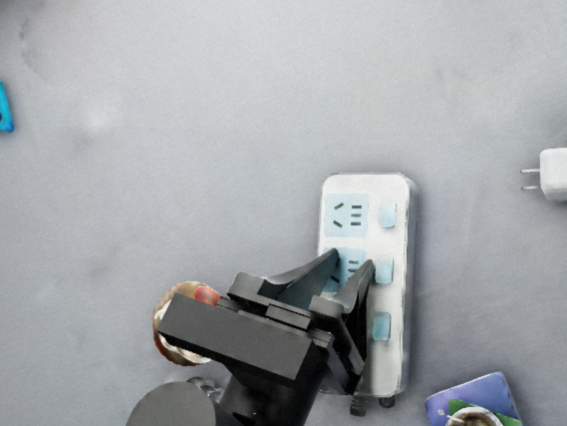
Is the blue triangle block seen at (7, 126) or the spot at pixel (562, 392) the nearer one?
spot at pixel (562, 392)
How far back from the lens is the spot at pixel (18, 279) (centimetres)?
84.2
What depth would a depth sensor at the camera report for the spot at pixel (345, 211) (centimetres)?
70.8
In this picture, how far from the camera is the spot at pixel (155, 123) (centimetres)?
81.8
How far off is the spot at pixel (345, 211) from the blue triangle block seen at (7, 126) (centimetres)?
34.2
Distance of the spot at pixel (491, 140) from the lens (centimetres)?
71.0
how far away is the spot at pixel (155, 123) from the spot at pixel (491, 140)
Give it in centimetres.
29.1
